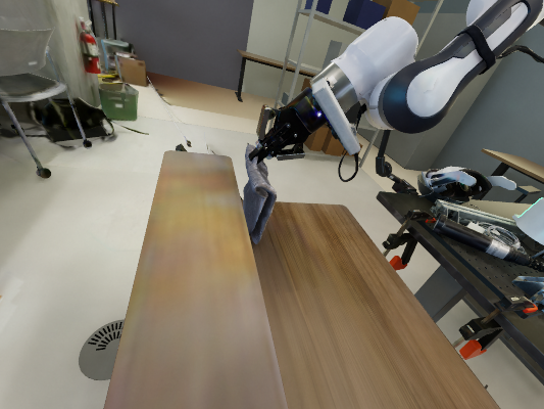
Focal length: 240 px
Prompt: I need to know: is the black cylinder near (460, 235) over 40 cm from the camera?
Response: yep

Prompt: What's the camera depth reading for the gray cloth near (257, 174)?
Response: roughly 46.2 cm

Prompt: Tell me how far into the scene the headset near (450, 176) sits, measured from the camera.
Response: roughly 69.1 cm

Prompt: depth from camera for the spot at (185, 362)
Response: roughly 23.1 cm

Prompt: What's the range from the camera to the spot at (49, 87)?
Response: roughly 160.9 cm

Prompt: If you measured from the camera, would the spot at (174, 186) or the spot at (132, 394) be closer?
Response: the spot at (132, 394)

